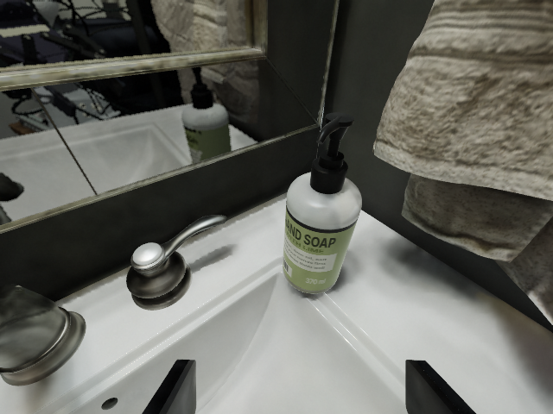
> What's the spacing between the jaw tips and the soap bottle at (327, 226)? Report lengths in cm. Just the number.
10.5
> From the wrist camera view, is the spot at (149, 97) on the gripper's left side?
Yes
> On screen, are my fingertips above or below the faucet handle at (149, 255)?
Below
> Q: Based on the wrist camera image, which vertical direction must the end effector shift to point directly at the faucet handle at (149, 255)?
up
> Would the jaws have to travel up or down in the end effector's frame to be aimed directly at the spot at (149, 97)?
up
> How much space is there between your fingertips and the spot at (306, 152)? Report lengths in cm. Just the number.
32.0
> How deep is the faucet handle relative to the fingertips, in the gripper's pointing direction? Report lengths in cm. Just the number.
12.1
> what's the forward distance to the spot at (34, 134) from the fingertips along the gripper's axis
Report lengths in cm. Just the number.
5.6
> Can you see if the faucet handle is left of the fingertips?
Yes
